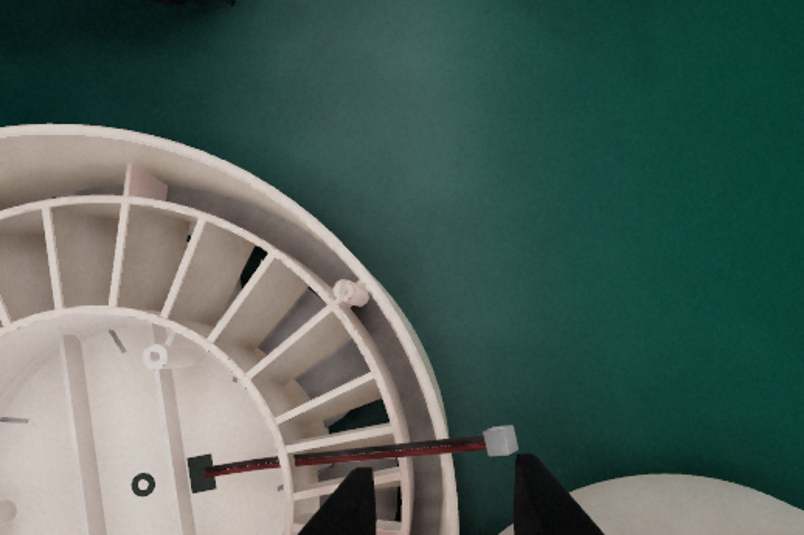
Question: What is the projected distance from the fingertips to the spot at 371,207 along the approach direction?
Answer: ~8.6 centimetres

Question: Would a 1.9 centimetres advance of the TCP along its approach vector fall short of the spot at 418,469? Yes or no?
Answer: yes

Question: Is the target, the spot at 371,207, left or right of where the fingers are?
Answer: left

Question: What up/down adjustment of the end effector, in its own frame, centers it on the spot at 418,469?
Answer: 2.2 centimetres down

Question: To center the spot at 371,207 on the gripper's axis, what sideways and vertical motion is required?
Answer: 2.0 centimetres left, 2.0 centimetres up

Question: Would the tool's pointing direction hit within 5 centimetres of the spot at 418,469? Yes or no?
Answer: yes

